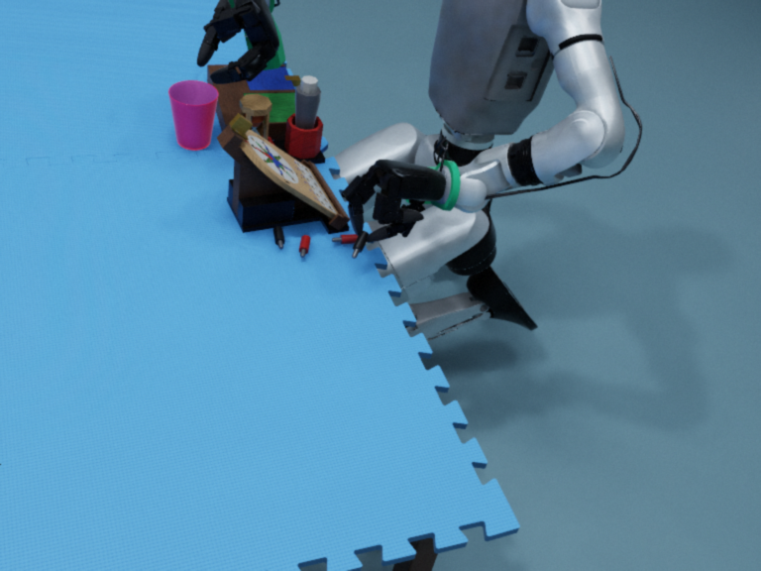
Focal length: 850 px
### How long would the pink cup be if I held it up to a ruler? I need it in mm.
Around 106 millimeters.

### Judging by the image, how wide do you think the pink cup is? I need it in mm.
Around 63 millimeters.

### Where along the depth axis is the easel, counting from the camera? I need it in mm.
Around 1182 millimeters.

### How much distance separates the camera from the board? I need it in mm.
Around 1174 millimeters.

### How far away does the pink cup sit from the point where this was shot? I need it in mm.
Around 1324 millimeters.

